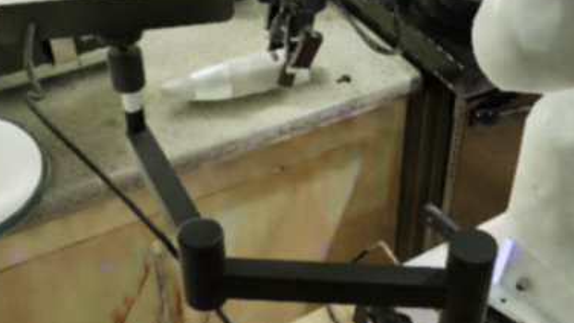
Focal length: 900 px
Estimate depth: the can at pixel (260, 72).
[A] 2.20 meters
[B] 1.27 meters

B

Depth order question: does the spot at pixel (299, 314) come after the spot at pixel (75, 262) going away from the camera?
[A] No
[B] Yes

B

Does the camera see the spot at pixel (425, 299) at a greater distance than the spot at pixel (292, 134)?
[A] Yes
[B] No

B

How far is it from the spot at pixel (299, 314) over to the spot at pixel (425, 299)?
[A] 1.65 meters
[B] 0.96 meters
[C] 0.55 meters
[D] 0.32 meters

B

Quick sanity check: the spot at pixel (252, 15) more than 0.71 meters out from the camera?
[A] Yes
[B] No

A

What is the range offset of the spot at pixel (351, 227) behind the spot at pixel (241, 95)?
[A] 0.24 meters
[B] 0.08 meters
[C] 0.14 meters
[D] 0.05 meters

A

How far is the can at pixel (260, 72) to the spot at pixel (252, 15)?
[A] 0.23 meters
[B] 0.11 meters

A

